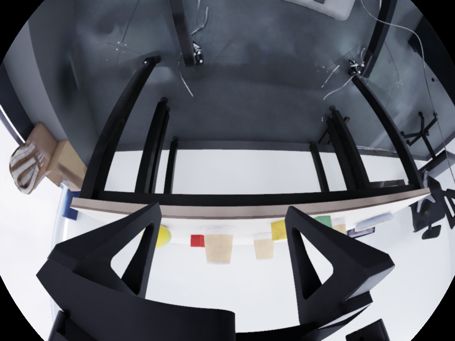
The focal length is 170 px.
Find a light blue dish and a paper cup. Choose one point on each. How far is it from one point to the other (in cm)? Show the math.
Light blue dish: pixel (376, 218), depth ≈ 45.9 cm
Paper cup: pixel (222, 238), depth ≈ 33.9 cm
Gap across the image ≈ 56.8 cm
Depth gap = 45.9 - 33.9 = 12.0 cm
Distance = sqrt(gap across the image^2 + depth gap^2) = sqrt(56.8^2 + 12.0^2) = 58.1 cm
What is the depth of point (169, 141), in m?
1.333
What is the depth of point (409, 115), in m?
0.884
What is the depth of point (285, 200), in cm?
36.2
